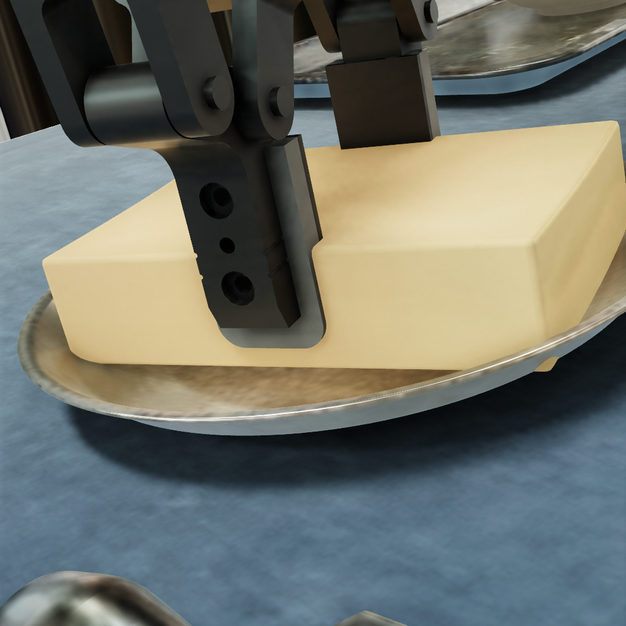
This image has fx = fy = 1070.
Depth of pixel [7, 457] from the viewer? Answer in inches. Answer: ~8.1 inches
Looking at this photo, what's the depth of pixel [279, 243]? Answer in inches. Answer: ~7.2 inches
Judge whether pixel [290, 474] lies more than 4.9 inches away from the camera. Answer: Yes
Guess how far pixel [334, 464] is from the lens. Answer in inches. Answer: ~7.0 inches
